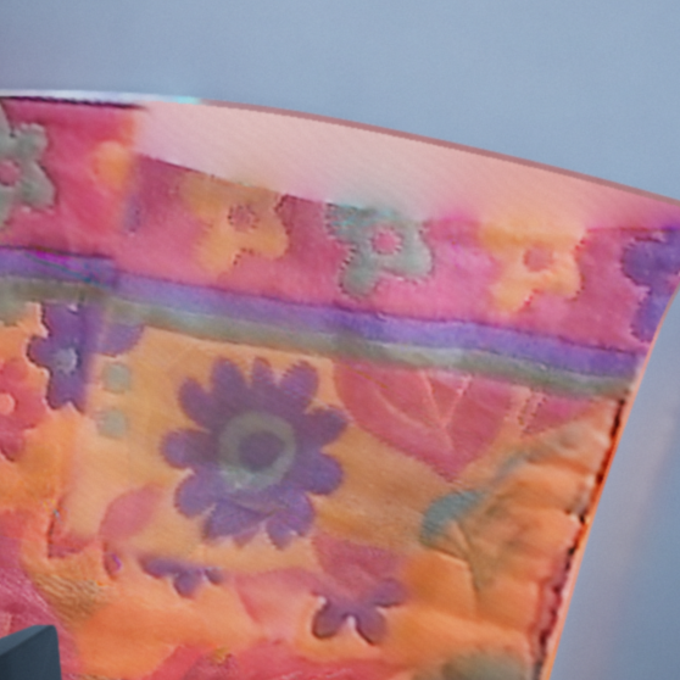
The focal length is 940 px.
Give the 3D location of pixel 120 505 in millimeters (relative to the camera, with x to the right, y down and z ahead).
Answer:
(-63, 47, 266)

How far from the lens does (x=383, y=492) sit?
262mm

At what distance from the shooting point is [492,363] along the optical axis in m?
0.249

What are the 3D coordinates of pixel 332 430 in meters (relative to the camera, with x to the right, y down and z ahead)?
(-0.002, 0.025, 0.257)

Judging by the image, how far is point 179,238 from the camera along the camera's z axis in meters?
0.243

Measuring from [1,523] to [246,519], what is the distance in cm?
7.1

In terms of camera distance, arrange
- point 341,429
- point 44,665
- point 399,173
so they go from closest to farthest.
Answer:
point 44,665
point 399,173
point 341,429

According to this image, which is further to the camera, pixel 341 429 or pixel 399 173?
pixel 341 429

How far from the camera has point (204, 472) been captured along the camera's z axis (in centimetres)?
26.2

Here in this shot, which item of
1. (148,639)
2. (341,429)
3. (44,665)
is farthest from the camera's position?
(148,639)

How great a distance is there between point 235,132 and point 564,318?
0.097 meters

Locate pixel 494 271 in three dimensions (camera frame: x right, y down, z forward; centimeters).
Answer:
(4.0, -1.8, 24.2)

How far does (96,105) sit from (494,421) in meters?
0.132

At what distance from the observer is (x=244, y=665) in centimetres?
28.0

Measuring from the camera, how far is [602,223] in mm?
238

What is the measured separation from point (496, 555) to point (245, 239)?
0.113 metres

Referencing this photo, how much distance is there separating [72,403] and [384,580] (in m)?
0.102

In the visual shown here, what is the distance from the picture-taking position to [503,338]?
24.7 centimetres

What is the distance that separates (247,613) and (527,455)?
9.4 cm

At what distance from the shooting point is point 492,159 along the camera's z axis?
23.4 centimetres

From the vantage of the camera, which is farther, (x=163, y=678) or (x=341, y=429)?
(x=163, y=678)

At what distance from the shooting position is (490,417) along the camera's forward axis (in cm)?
25.3
